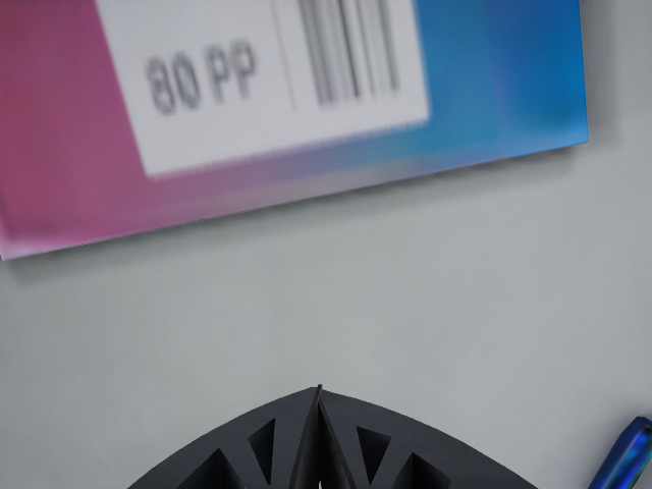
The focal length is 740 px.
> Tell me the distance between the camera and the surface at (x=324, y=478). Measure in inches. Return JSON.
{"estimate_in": 4.2}
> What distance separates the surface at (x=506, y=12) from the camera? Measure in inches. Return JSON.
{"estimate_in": 6.4}
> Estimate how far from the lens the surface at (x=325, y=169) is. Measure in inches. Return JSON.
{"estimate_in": 6.8}
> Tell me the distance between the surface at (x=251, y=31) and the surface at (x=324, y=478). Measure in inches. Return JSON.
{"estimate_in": 3.9}
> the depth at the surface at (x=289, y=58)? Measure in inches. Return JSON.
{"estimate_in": 6.4}
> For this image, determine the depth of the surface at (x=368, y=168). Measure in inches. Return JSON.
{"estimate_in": 6.8}
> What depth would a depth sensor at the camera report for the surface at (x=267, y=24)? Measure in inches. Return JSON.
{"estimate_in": 6.3}
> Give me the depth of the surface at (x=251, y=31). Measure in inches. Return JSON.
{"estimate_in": 6.4}
